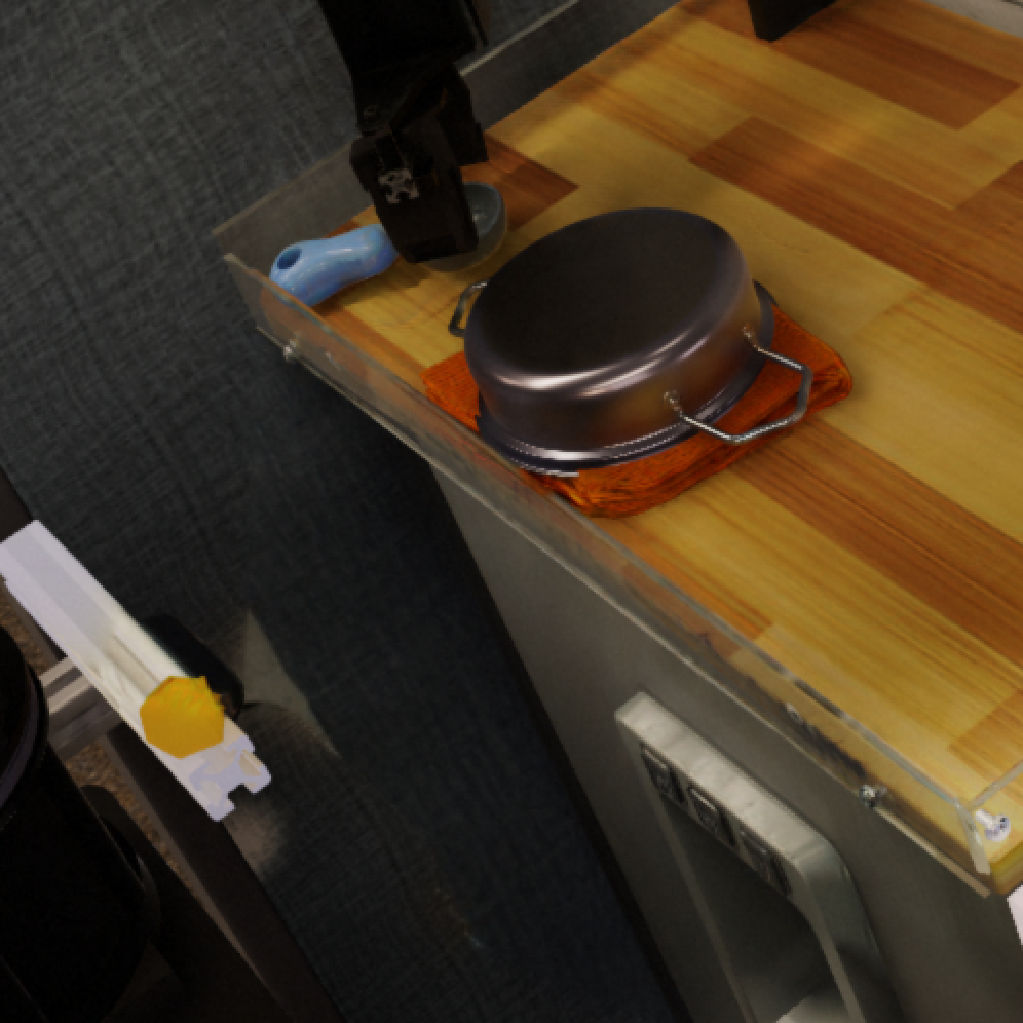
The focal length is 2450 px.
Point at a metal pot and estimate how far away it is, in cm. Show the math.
Location: (584, 366)
Edges: (477, 386), (774, 298)
Size in the image = √((774 − 477)² + (386 − 298)²) = 310 px
Real size ≈ 9.5 cm
Distance = focal length × real size ÷ size in the image = 2450 × 9.5 ÷ 310 = 75.1 cm
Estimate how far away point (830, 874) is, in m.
0.718
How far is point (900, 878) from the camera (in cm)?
68.2
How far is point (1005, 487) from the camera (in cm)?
65.8
